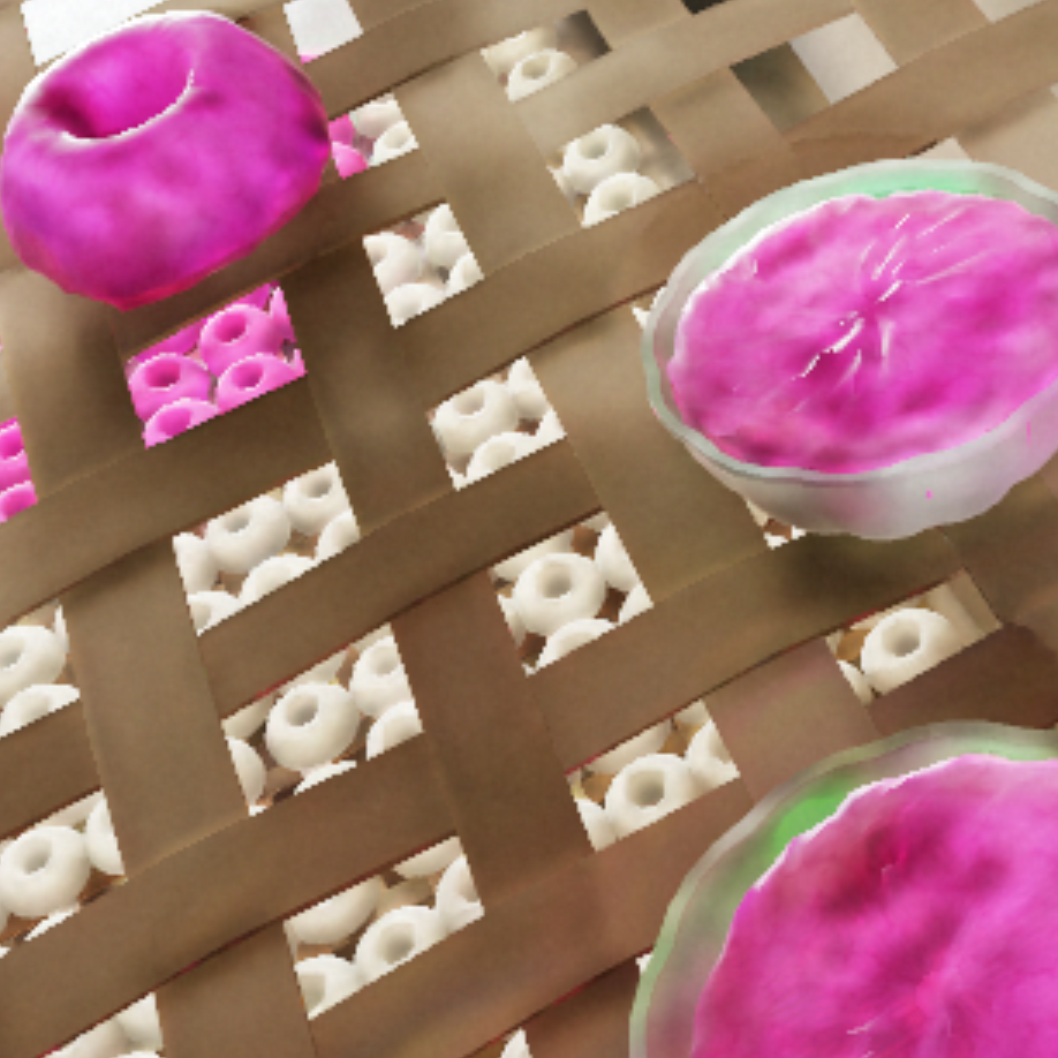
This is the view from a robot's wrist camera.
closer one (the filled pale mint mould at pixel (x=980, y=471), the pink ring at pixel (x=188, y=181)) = The filled pale mint mould.
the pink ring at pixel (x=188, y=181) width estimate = 6 centimetres.
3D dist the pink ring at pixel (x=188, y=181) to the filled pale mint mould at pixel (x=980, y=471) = 16 centimetres.
